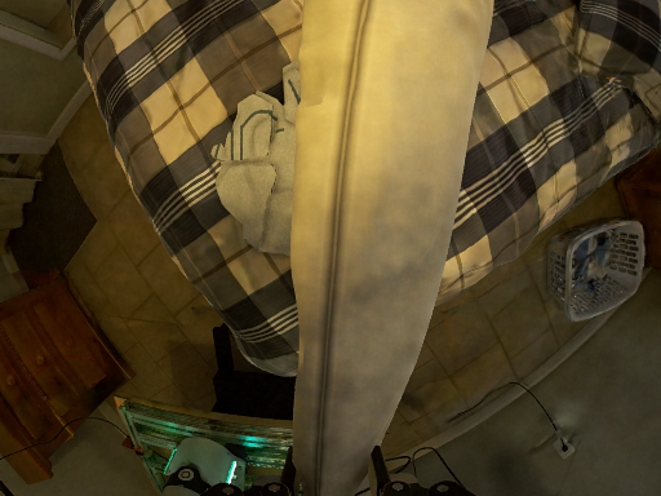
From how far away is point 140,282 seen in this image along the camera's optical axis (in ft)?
4.33

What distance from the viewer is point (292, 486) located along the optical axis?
106 mm

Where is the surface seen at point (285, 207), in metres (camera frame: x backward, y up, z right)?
(-0.521, 0.070, -0.076)

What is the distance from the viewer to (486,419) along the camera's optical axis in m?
1.34

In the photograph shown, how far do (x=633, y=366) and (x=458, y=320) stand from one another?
98.3cm

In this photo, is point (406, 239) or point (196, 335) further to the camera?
point (196, 335)

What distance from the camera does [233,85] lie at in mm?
496

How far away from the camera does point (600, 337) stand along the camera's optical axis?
1176 mm

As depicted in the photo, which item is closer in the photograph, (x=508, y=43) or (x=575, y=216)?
(x=508, y=43)

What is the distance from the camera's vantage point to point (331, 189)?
0.09 m

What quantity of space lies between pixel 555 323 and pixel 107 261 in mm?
2380

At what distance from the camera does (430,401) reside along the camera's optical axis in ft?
4.60

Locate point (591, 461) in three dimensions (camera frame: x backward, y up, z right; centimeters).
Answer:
(-70.8, -87.0, 106.4)

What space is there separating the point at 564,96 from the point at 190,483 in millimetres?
1109

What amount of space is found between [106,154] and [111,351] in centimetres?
104.1

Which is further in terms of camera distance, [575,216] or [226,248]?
[575,216]

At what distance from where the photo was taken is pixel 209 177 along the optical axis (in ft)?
1.75
